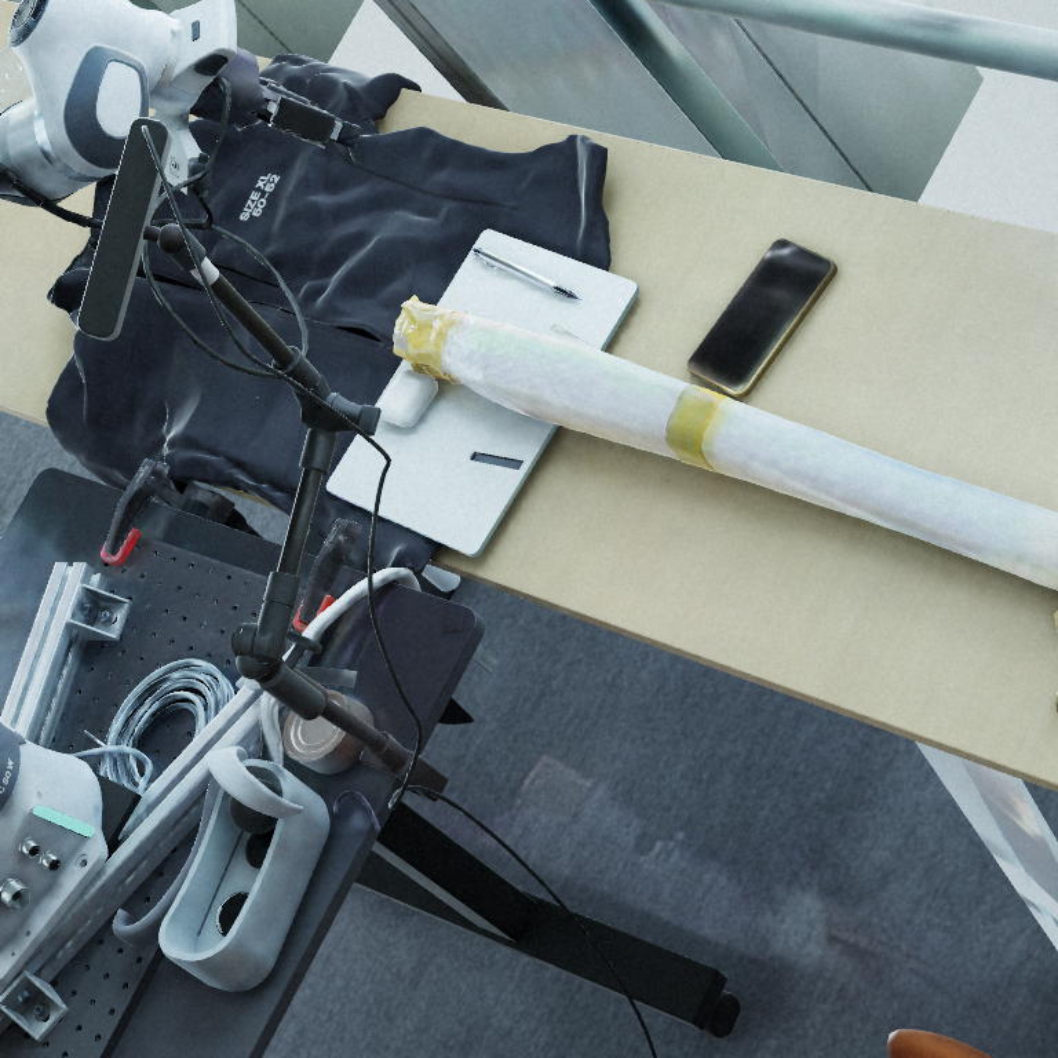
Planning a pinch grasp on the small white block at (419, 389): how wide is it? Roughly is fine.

6cm.

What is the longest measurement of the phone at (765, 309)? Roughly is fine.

15cm.

